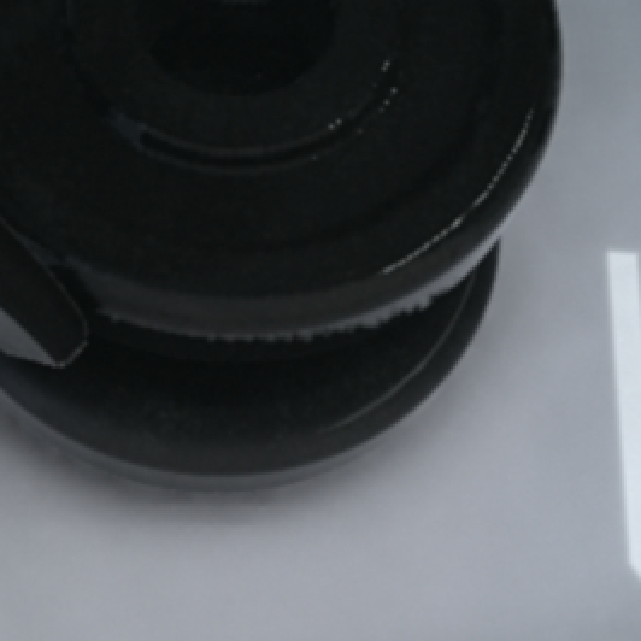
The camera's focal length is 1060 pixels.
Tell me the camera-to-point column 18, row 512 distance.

16.2 cm

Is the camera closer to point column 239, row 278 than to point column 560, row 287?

yes

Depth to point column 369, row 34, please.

15.2 cm

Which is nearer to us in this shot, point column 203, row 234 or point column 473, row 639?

point column 203, row 234

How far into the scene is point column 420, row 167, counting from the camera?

14.8 cm

